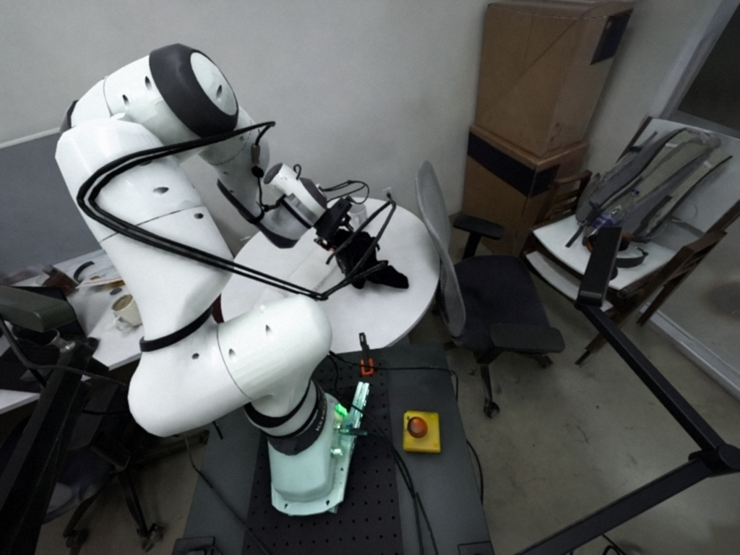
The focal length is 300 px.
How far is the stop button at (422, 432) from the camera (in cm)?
60.8
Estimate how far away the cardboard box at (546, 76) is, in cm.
135.0
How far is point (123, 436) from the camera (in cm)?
166.7
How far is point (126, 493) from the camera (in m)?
1.348
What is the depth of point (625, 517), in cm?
39.3
